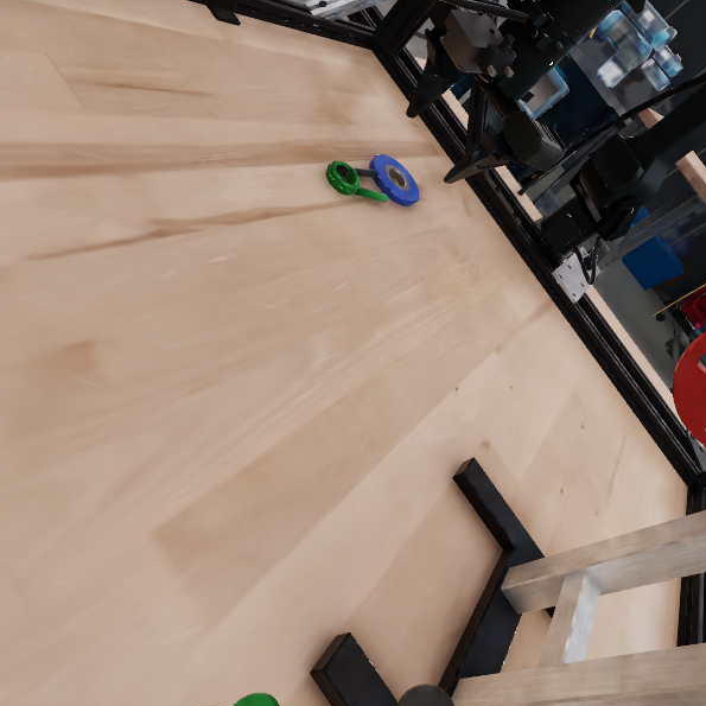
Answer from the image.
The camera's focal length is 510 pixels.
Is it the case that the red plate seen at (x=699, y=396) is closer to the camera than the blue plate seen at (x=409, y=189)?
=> yep
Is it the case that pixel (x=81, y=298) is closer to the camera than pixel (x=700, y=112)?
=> yep
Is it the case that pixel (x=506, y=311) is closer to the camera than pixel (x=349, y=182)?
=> nope
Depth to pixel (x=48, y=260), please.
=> I'd say 269 mm.
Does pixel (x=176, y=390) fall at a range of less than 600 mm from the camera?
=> yep
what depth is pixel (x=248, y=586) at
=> Roughly 255 mm.
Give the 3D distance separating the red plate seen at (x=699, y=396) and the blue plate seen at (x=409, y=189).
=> Around 342 mm.
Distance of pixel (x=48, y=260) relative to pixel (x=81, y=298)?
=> About 24 mm.
